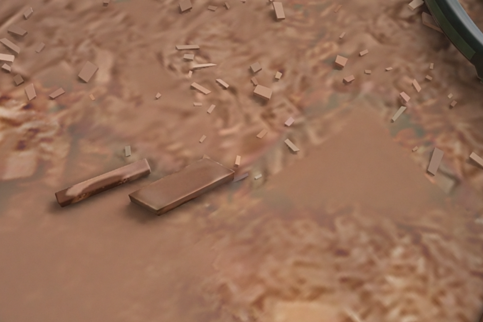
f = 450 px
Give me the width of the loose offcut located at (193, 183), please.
0.017 metres.
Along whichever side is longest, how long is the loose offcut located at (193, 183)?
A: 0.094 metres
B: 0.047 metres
B
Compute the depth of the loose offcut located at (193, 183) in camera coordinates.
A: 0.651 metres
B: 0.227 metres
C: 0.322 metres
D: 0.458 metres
B
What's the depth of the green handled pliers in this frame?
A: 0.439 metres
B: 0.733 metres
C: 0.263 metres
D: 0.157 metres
C
